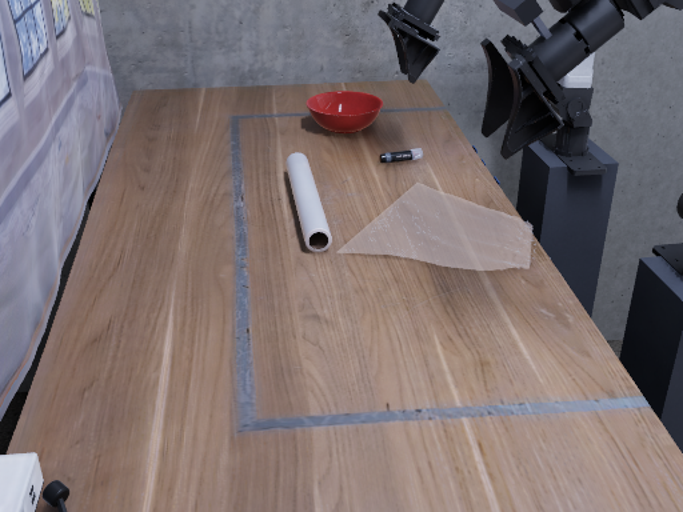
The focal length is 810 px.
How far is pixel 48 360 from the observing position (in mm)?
1002

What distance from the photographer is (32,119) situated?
104.9 centimetres

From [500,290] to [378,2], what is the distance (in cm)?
103.5

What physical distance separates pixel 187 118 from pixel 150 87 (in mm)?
247

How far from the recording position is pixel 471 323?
1075 mm

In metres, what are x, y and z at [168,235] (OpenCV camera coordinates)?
(-0.276, -0.033, 1.297)

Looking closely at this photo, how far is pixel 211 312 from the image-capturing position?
1.10 meters

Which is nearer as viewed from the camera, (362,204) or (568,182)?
(362,204)

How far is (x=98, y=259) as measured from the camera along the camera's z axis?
1228mm

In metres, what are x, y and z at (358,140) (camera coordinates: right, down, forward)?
(0.034, -0.237, 1.667)

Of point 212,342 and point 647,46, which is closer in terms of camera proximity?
point 212,342

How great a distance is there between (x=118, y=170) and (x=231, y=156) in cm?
21.7

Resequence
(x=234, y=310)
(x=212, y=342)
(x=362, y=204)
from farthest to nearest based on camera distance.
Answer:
1. (x=362, y=204)
2. (x=234, y=310)
3. (x=212, y=342)

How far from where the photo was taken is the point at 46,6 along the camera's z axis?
1.17m

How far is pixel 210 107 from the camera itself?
1.85 m

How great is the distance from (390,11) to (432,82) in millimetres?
646

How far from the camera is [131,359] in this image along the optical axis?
1.00 metres
